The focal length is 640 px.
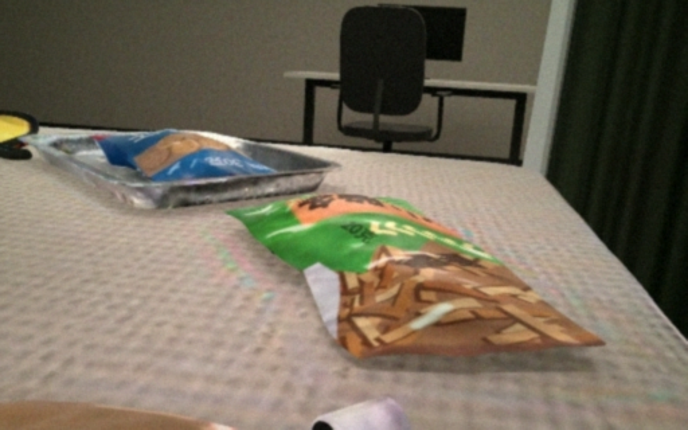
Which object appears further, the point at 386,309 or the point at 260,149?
the point at 260,149

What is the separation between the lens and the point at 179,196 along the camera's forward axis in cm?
40.0

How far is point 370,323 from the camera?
0.223 meters

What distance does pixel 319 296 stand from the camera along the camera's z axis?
0.255 m

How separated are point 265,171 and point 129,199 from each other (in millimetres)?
116

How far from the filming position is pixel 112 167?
0.521 meters

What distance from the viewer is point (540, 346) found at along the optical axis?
213mm

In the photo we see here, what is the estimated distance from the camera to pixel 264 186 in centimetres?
44.0

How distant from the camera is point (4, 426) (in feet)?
0.501

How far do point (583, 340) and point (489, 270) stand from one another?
0.059 m

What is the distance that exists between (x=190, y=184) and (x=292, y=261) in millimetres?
137

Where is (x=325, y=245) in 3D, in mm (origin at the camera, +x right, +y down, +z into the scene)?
(-8, 13, 281)

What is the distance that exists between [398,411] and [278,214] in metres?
0.177

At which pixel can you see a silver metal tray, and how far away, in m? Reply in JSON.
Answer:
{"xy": [112, 178], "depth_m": 0.387}

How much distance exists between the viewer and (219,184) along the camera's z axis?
414mm

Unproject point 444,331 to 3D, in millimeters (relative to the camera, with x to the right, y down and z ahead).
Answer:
(34, 40, 218)

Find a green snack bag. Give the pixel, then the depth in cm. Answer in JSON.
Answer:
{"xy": [406, 278], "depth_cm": 24.2}

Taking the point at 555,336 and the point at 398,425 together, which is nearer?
the point at 398,425

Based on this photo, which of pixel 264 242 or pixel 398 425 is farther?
pixel 264 242
